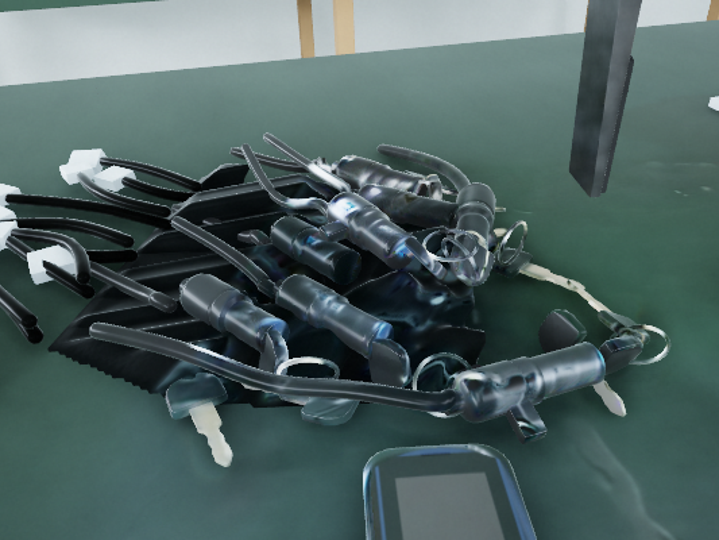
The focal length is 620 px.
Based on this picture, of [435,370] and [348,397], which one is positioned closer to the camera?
[348,397]

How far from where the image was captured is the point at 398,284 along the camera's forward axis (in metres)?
0.28

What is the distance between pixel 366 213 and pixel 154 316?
0.375ft

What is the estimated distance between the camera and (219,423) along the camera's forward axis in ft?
0.79

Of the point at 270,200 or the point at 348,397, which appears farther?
the point at 270,200

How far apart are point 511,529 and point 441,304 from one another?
11.3 cm

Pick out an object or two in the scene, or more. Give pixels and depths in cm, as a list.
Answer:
- ignition switch (484, 402): 22.2 cm

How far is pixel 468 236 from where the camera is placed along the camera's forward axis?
0.27 meters

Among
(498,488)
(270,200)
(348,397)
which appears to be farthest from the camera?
(270,200)

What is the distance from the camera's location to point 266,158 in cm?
43.8

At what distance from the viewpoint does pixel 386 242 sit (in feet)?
0.93

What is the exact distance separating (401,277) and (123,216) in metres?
0.21

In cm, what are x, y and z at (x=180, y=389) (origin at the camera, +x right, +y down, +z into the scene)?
(-7.4, 4.9, 25.5)

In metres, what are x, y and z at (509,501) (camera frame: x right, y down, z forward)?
(0.046, 0.071, 0.189)

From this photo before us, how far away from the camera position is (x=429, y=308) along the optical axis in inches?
10.74

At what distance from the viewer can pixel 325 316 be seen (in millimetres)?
266

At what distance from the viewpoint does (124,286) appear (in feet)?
1.04

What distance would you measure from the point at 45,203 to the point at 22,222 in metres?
0.04
